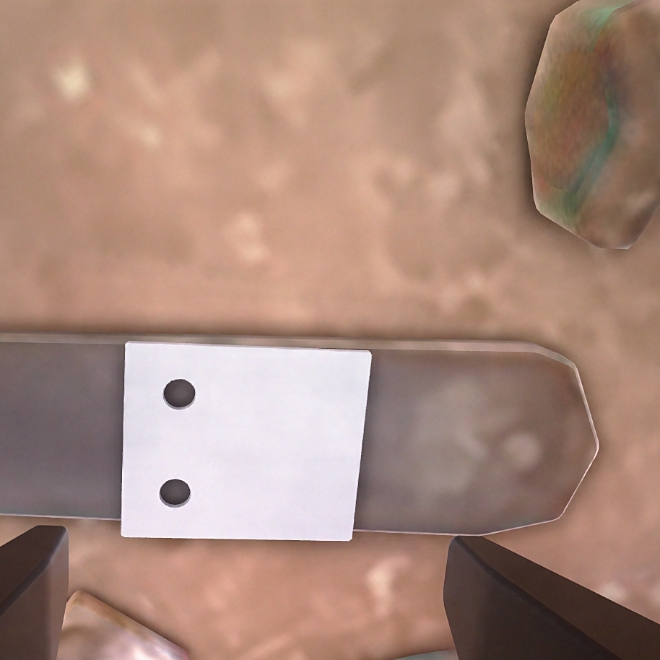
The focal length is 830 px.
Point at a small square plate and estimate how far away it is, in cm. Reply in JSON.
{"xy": [266, 443], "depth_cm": 14.7}
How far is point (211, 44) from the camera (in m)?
0.13
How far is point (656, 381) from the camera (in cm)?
15.7
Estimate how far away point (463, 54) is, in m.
0.14
